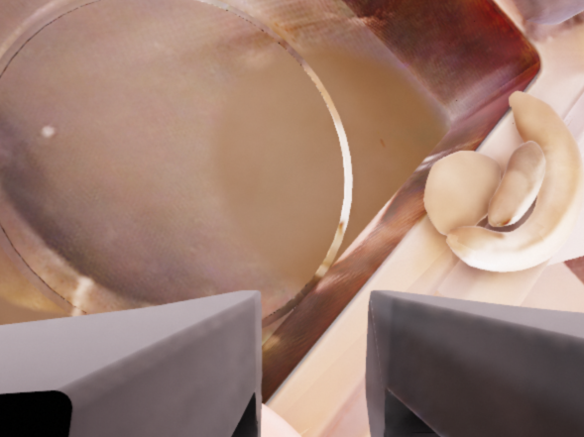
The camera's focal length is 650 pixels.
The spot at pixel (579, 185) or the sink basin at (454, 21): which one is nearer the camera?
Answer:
The spot at pixel (579, 185).
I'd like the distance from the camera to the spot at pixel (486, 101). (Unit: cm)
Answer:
~48.5 cm.
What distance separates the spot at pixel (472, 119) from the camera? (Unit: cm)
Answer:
~48.3 cm.
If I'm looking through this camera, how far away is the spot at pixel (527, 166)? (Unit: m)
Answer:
~0.374 m.
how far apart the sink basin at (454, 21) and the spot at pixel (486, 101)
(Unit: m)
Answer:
~0.064 m.
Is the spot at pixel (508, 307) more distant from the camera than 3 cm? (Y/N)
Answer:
Y.
